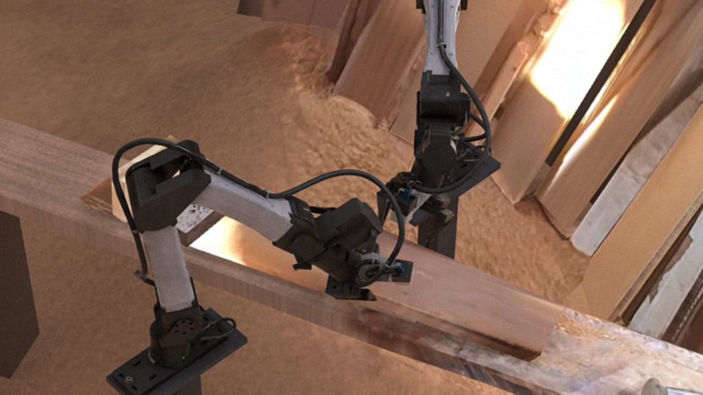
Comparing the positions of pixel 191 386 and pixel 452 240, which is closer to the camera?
pixel 191 386

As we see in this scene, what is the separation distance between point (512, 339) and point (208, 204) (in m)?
0.597

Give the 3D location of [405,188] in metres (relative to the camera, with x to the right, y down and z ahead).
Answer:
(0.089, -0.015, 2.941)

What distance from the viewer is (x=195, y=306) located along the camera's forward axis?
2.799 meters

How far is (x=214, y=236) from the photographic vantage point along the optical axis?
122.31 inches

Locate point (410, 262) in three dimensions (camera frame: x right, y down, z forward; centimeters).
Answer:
(9.5, 10.4, 284.4)

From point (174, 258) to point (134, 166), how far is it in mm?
163

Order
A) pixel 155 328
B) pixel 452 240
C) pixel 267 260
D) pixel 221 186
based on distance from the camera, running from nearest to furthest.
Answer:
pixel 221 186 < pixel 155 328 < pixel 267 260 < pixel 452 240

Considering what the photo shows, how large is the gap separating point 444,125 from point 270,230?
0.405m

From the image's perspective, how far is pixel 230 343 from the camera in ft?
9.657

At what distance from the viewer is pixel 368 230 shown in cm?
277.9

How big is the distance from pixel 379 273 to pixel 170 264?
13.33 inches

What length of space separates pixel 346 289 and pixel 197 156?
15.70 inches

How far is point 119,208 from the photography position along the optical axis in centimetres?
311.7

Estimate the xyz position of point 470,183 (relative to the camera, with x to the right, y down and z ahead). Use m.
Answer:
(0.216, -0.026, 3.220)

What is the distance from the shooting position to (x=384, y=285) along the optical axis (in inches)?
117.21

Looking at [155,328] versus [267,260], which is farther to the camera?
[267,260]

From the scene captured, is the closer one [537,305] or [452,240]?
[537,305]

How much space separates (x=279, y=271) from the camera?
10.004ft

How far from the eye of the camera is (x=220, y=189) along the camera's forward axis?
8.668 feet

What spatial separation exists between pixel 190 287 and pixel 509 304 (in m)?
0.554

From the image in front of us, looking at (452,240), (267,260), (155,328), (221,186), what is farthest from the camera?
(452,240)

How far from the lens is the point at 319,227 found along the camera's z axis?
279.3 cm
